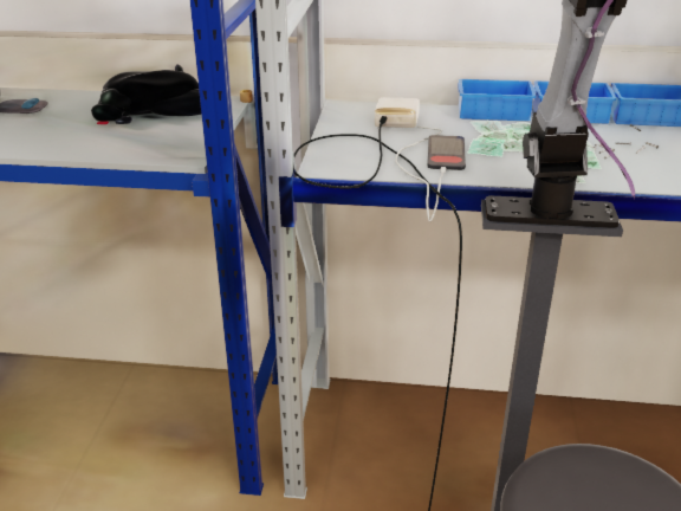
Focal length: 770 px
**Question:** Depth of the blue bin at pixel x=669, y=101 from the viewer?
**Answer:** 1.51m, roughly.

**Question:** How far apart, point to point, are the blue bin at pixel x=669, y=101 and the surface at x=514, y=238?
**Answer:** I'd say 0.47m.

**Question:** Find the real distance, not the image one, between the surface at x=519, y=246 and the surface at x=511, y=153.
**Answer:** That's roughly 0.44m.

